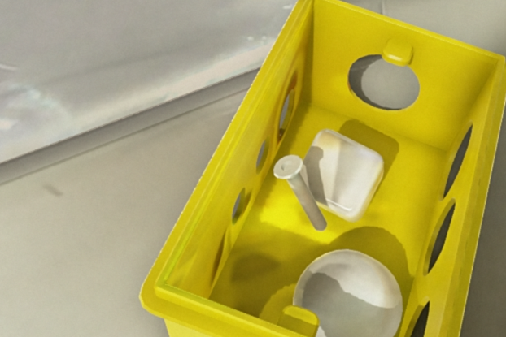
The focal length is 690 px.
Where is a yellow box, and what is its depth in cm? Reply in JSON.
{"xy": [209, 295], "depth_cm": 17.4}
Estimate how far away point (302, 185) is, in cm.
15.9
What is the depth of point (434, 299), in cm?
15.1
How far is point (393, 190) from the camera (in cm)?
20.3
